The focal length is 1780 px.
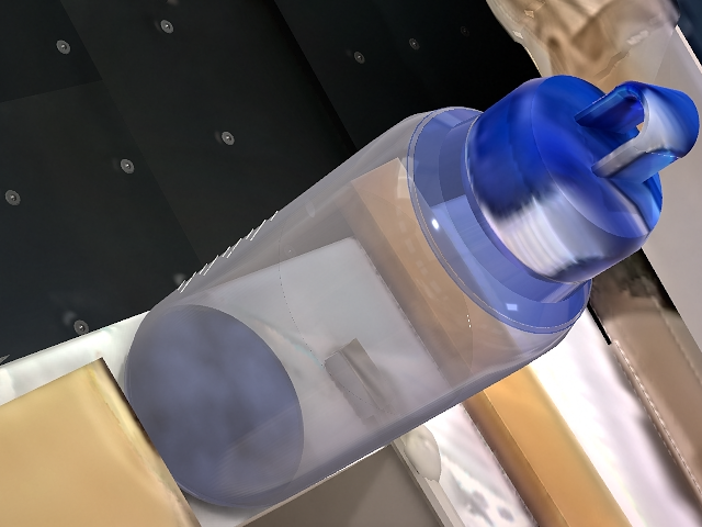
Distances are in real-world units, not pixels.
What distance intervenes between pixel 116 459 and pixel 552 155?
0.22 m

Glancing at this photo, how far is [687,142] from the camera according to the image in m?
0.60

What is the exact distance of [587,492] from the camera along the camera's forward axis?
2.915 feet

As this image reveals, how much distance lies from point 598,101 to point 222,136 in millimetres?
444

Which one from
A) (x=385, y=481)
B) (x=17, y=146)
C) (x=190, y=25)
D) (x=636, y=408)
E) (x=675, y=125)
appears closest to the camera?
(x=675, y=125)

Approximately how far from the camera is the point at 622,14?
0.92m

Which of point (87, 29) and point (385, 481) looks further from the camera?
point (87, 29)

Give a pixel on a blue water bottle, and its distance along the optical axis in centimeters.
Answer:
(412,260), 61.7 centimeters

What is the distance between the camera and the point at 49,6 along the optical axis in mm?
974

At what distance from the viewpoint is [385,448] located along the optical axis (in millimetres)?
847

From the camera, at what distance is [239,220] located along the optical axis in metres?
1.00

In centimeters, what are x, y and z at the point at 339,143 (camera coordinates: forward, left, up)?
(108.5, 0.7, 7.3)

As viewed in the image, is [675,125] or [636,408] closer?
[675,125]

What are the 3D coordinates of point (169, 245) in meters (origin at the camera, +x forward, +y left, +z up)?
(0.953, 0.098, 0.010)

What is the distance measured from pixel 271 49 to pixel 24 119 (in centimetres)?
20.7

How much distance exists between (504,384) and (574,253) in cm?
28.5

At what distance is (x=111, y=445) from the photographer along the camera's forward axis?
2.315ft

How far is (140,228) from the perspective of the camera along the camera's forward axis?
94.4cm
